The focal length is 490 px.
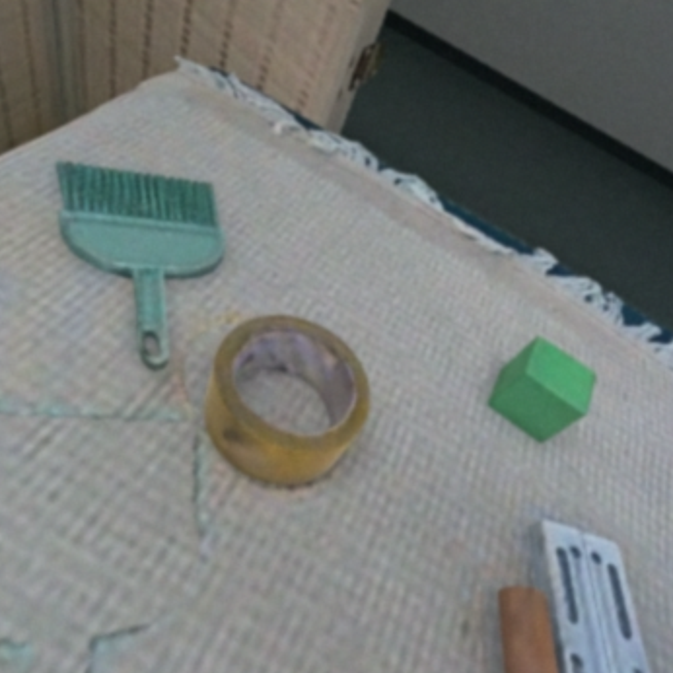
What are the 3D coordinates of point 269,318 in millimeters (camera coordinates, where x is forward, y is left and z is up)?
(316, 46, 10)

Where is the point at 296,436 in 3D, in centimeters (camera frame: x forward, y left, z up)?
(26.9, 2.4, -5.7)

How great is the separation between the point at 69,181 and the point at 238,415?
0.828 ft

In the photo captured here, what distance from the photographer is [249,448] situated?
269mm

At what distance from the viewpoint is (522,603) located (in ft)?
0.910

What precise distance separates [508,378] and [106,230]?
1.078ft

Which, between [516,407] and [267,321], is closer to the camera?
[267,321]

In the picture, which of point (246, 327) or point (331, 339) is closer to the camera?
point (246, 327)

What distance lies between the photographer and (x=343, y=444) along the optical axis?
27.8cm

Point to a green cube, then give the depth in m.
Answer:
(530,391), 0.376 m

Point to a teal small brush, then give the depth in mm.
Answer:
(191, 251), 377 mm

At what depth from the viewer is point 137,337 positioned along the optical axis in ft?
1.029

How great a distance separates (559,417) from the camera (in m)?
0.376

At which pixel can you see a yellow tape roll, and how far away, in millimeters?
[251, 343], 308 millimeters

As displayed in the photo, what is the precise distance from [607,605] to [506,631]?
0.274ft

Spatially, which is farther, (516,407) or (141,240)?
(516,407)

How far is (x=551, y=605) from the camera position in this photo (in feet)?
0.982

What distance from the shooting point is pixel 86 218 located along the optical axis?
35.8 cm

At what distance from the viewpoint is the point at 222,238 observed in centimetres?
39.6

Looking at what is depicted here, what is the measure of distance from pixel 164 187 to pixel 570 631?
0.433 metres
